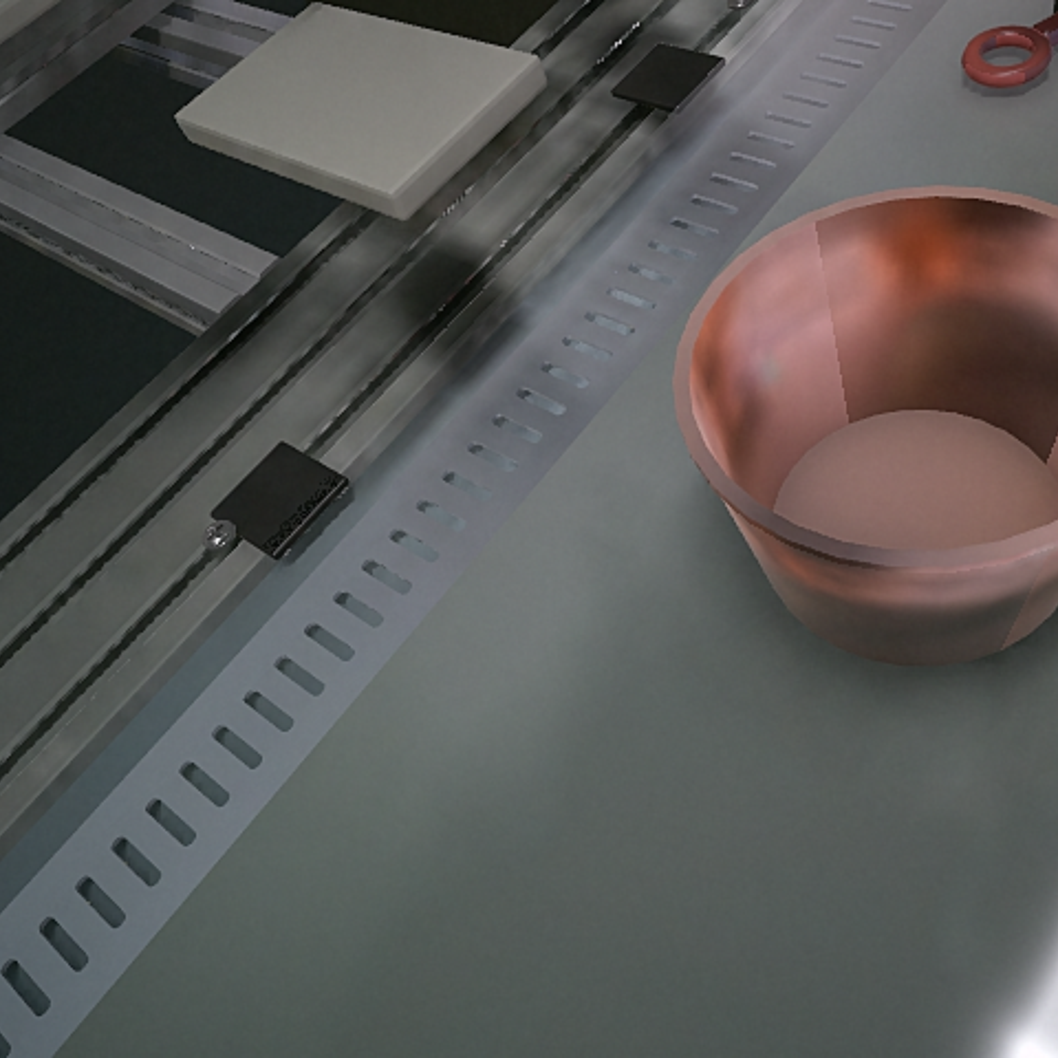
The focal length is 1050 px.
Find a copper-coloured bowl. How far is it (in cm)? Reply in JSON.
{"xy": [948, 452], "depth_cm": 25.1}
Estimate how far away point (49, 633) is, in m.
0.289
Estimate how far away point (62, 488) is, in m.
0.320
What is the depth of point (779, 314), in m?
0.230
